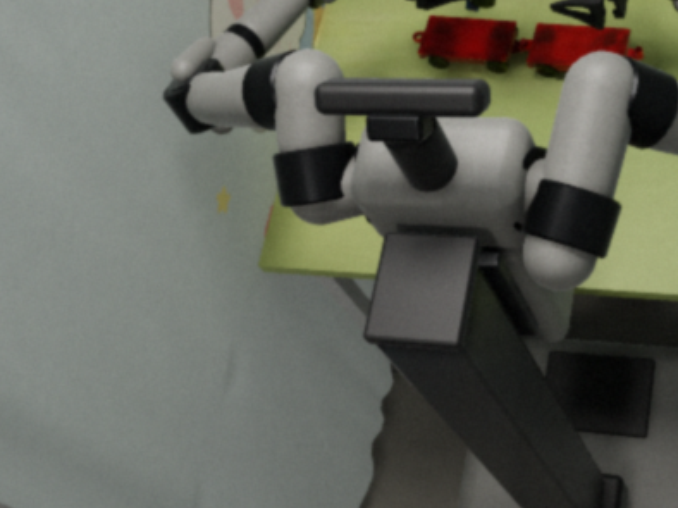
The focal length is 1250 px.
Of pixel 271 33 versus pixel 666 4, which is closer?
pixel 271 33

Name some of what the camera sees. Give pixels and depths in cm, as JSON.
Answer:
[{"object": "red toy carriage", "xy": [487, 43], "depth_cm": 198.9}]

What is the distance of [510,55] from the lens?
1.983 meters

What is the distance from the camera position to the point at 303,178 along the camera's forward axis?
55.19 inches

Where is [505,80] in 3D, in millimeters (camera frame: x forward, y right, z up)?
(2002, 268, 281)

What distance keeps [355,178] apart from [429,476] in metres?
1.300

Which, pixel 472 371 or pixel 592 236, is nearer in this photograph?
pixel 592 236

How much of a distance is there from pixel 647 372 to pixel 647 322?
282mm

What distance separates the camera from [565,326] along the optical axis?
5.320 feet

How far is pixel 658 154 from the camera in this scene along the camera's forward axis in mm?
1856

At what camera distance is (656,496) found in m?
2.175

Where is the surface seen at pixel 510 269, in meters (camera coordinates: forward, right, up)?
(1.438, 0.198, -0.018)

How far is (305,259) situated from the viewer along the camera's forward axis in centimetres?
198.9

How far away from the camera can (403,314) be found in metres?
1.329

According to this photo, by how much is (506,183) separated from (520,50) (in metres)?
0.725

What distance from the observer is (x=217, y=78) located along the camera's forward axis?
153.6 centimetres

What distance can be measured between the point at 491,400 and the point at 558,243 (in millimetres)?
253

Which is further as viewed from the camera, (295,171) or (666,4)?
(666,4)
